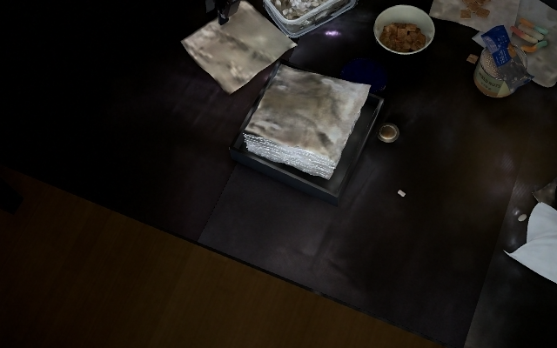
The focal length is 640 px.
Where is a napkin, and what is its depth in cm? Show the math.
Pixel: (231, 44)
Endpoints: (203, 69), (268, 20)
Apparent size = √((268 - 203)² + (69 - 20)²) = 81 px
Real size ≈ 17.2 cm
Depth = focal length × real size / apparent size = 640 × 17.2 / 81 = 135.9 cm
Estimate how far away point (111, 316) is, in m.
1.83
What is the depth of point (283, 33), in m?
1.30
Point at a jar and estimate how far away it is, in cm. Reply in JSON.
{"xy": [486, 76], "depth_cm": 117.3}
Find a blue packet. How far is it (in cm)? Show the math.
Pixel: (495, 35)
Endpoints: (496, 64), (516, 52)
Apparent size = √((516 - 496)² + (64 - 52)²) = 23 px
Real size ≈ 4.2 cm
Depth = focal length × real size / apparent size = 640 × 4.2 / 23 = 116.9 cm
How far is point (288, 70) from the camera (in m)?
1.18
